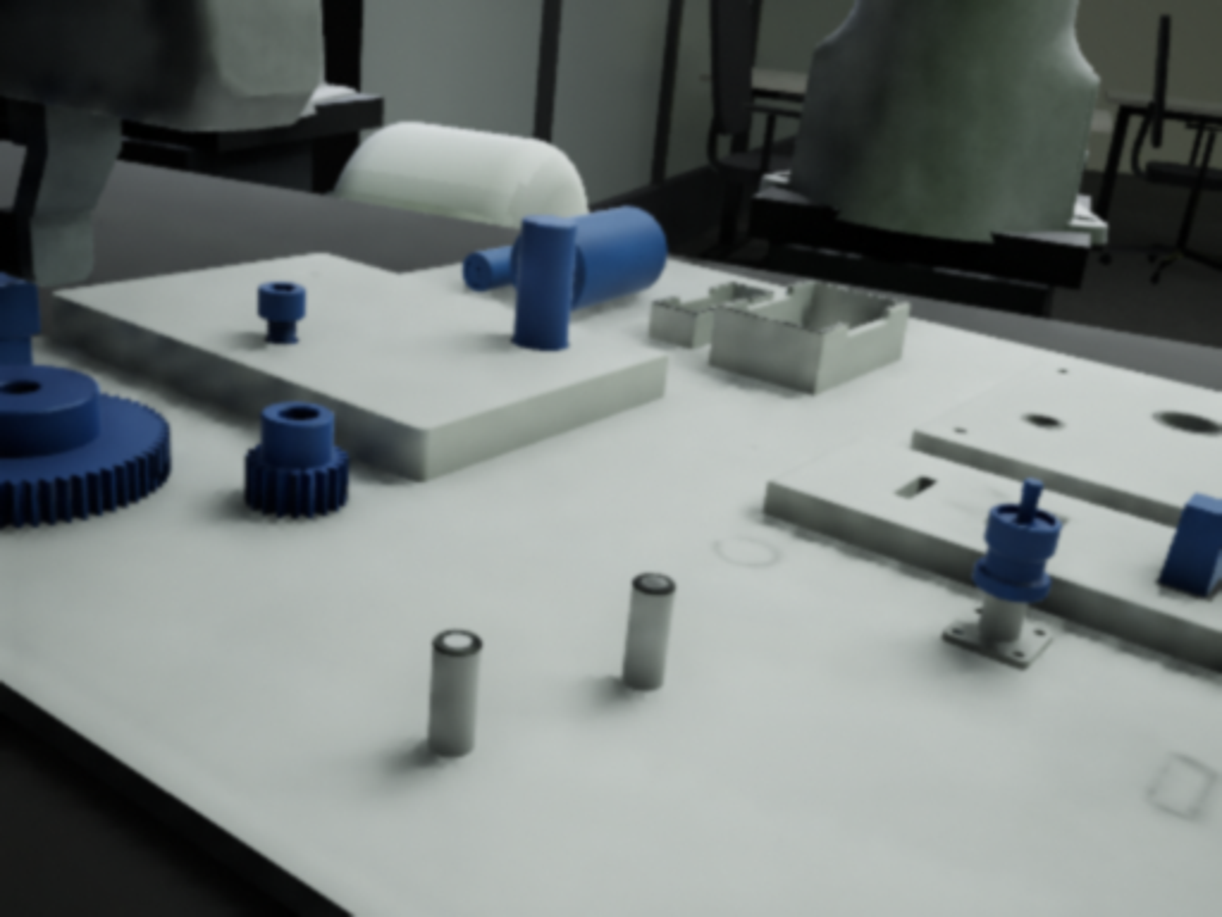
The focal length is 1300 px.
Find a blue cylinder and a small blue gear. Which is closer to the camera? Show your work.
Blue cylinder: pixel (535, 273), depth ≈ 36.4 cm
Small blue gear: pixel (306, 462), depth ≈ 27.9 cm
Compare the depths: 27.9 < 36.4
Closer to the camera: small blue gear
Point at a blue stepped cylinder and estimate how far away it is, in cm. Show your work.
Position in the image: (1013, 536)
Edge pixels: (1006, 598), (1036, 480)
Size in pixels = √((1036 − 1006)² + (598 − 480)²) = 122 px
Physical size ≈ 2.3 cm
Distance = focal length × physical size ÷ size in pixels = 1300 × 2.3 ÷ 122 = 24.5 cm
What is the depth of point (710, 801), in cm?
19.9
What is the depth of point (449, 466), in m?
0.312
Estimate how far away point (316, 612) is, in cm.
24.2
